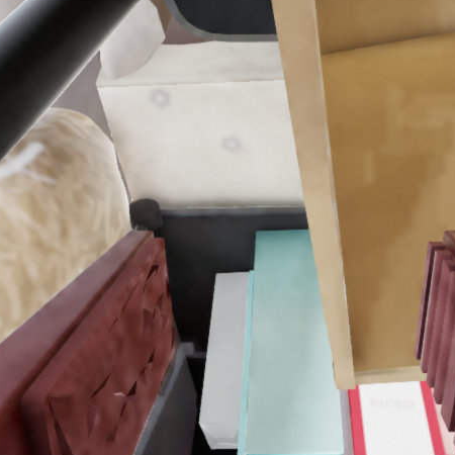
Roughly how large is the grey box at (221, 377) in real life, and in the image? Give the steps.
Physical span ≈ 15.5 cm
Endpoints: (217, 448), (229, 273)
Span in the image = √((229 − 217)² + (448 − 273)²) = 175 px
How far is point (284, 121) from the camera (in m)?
0.361
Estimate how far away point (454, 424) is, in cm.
6.6
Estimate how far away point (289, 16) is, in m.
0.081
